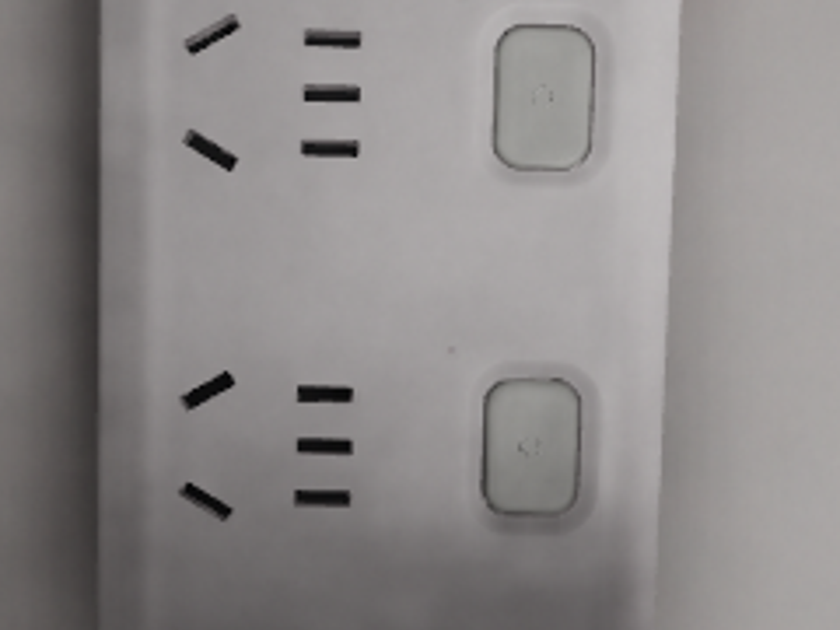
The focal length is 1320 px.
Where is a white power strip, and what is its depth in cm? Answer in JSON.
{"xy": [442, 327], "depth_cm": 16.0}
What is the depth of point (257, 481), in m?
0.161
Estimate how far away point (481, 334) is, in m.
0.160
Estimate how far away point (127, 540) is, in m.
0.163
